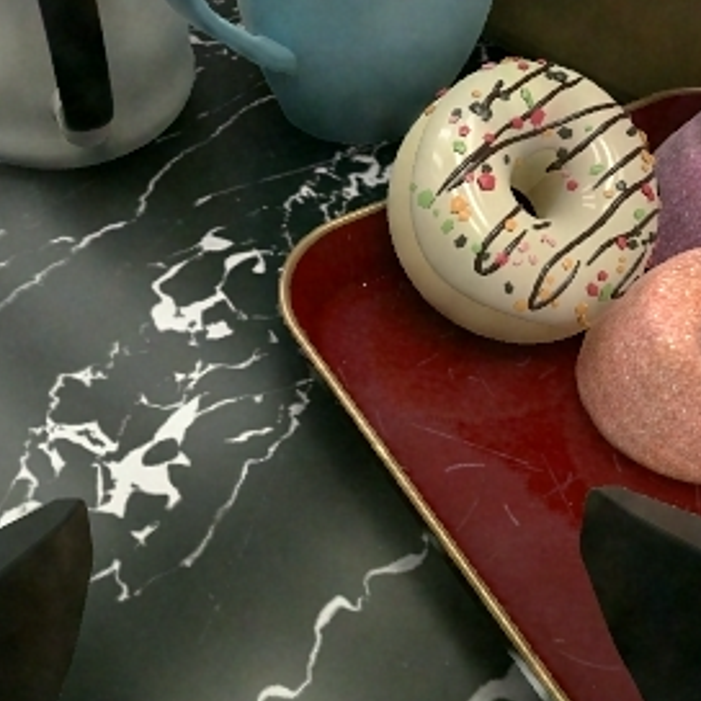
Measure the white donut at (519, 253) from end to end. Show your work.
Physical span ≈ 6.5 cm
Edges: (426, 298), (619, 106)
Apparent span = sqrt((619 - 426)^2 + (298 - 106)^2) = 272 px
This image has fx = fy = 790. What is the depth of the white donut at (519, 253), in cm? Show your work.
Depth = focal length * physical span / apparent span = 790 * 6.5 / 272 = 18.9 cm
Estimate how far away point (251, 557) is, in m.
0.182
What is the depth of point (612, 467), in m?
0.186
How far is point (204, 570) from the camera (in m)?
0.180
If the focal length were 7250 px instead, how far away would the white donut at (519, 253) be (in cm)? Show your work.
Depth = focal length * physical span / apparent span = 7250 * 6.5 / 272 = 173.3 cm
